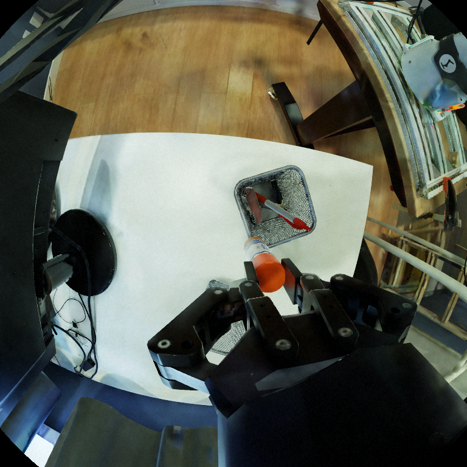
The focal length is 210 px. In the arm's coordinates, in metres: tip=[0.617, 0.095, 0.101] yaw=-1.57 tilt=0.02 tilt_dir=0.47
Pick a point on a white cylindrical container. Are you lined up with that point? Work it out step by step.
White cylindrical container: at (251, 244)
Where the gripper would land: (255, 246)
Error right in the image ≈ -0.006 m
Error up in the image ≈ 0.008 m
Image right, in the arm's axes = (cos(yaw), sin(yaw)) = (cos(-1.57), sin(-1.57)) = (0.001, -1.000)
Image up, in the arm's axes = (-sin(yaw), cos(yaw)) = (1.000, 0.001)
Move = error right × image right + error up × image up = -0.006 × (0.001, -1.000) + 0.008 × (1.000, 0.001) = (0.008, 0.006) m
Target = tip + move = (0.617, 0.095) + (0.008, 0.006) = (0.625, 0.101) m
Length of the move = √(0.008² + 0.006²) = 0.010 m
Lined up (within 0.02 m)? 0.010 < 0.02, so yes
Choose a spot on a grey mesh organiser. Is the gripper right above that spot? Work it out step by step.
Grey mesh organiser: at (264, 185)
Where the gripper would land: (255, 246)
Error right in the image ≈ 0.040 m
Error up in the image ≈ 0.069 m
Image right, in the arm's axes = (cos(yaw), sin(yaw)) = (cos(-1.57), sin(-1.57)) = (0.001, -1.000)
Image up, in the arm's axes = (-sin(yaw), cos(yaw)) = (1.000, 0.001)
Move = error right × image right + error up × image up = 0.040 × (0.001, -1.000) + 0.069 × (1.000, 0.001) = (0.069, -0.040) m
Target = tip + move = (0.617, 0.095) + (0.069, -0.040) = (0.686, 0.055) m
Length of the move = √(0.069² + (-0.040)²) = 0.080 m
Lined up (within 0.02 m)? 0.080 ≥ 0.02, so no
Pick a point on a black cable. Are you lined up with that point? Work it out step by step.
Black cable: at (50, 227)
Where the gripper would land: (255, 246)
Error right in the image ≈ -0.359 m
Error up in the image ≈ 0.038 m
Image right, in the arm's axes = (cos(yaw), sin(yaw)) = (cos(-1.57), sin(-1.57)) = (0.001, -1.000)
Image up, in the arm's axes = (-sin(yaw), cos(yaw)) = (1.000, 0.001)
Move = error right × image right + error up × image up = -0.359 × (0.001, -1.000) + 0.038 × (1.000, 0.001) = (0.038, 0.359) m
Target = tip + move = (0.617, 0.095) + (0.038, 0.359) = (0.655, 0.454) m
Length of the move = √(0.038² + 0.359²) = 0.361 m
Lined up (within 0.02 m)? 0.361 ≥ 0.02, so no
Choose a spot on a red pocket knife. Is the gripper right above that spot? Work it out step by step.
Red pocket knife: at (252, 205)
Where the gripper would land: (255, 246)
Error right in the image ≈ 0.010 m
Error up in the image ≈ 0.039 m
Image right, in the arm's axes = (cos(yaw), sin(yaw)) = (cos(-1.57), sin(-1.57)) = (0.001, -1.000)
Image up, in the arm's axes = (-sin(yaw), cos(yaw)) = (1.000, 0.001)
Move = error right × image right + error up × image up = 0.010 × (0.001, -1.000) + 0.039 × (1.000, 0.001) = (0.039, -0.010) m
Target = tip + move = (0.617, 0.095) + (0.039, -0.010) = (0.656, 0.085) m
Length of the move = √(0.039² + (-0.010)²) = 0.040 m
Lined up (within 0.02 m)? 0.040 ≥ 0.02, so no
